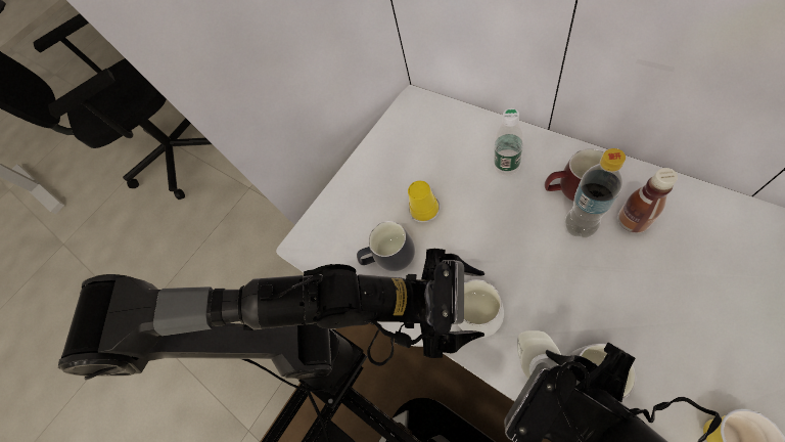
Does a 30 centimetres opening suffice to grasp the gray cup located at x=400, y=245 across its width? Write 1 for yes and 0 for no. 1
Does a 10 centimetres opening suffice to grasp the cola bottle located at x=588, y=207 across its width? Write 1 for yes and 0 for no. 1
